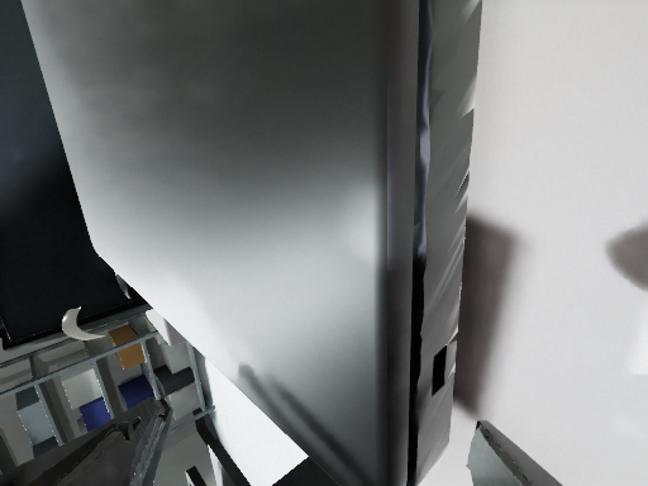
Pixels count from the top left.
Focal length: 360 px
**Question:** What side-to-side motion aligns the claw with the surface at (476, 161), in metres?
**Answer:** 0.049 right

**Question:** What's the forward offset of the surface at (270, 129) from the fingertips along the tool axis, in metres?
**Answer:** 0.035

**Question:** What is the Euclidean distance from the gripper fingertips to the surface at (517, 143), in metres?
**Answer:** 0.096

**Question:** Exercise: find the lateral displacement from the fingertips to the surface at (270, 129). Measure in metres.
**Answer:** 0.008 left

**Question:** How far should the fingers shift up or down, in the wrist frame, to be in line with the surface at (476, 161), in metres?
**Answer:** 0.066 up

